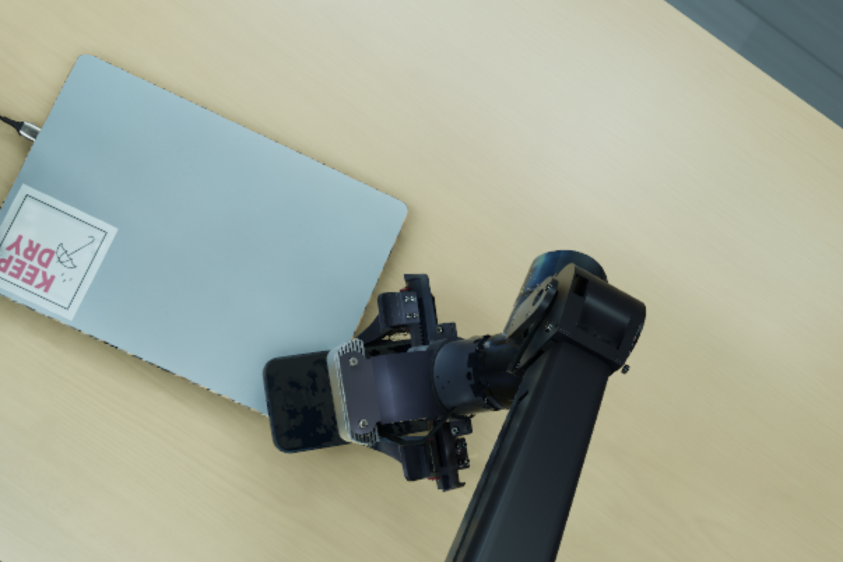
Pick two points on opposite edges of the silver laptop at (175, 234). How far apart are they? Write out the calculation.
Actual size ≈ 32.1 cm
Endpoints: (22, 164), (360, 319)
Apparent size = √((360 - 22)² + (319 - 164)²) = 372 px
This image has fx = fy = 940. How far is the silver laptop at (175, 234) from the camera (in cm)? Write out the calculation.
Distance = focal length × actual size / apparent size = 940 × 32.1 / 372 = 81.1 cm
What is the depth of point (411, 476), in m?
0.732
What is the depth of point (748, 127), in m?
0.913
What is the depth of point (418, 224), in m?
0.866
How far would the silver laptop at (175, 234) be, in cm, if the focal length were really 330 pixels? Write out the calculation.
Distance = focal length × actual size / apparent size = 330 × 32.1 / 372 = 28.5 cm
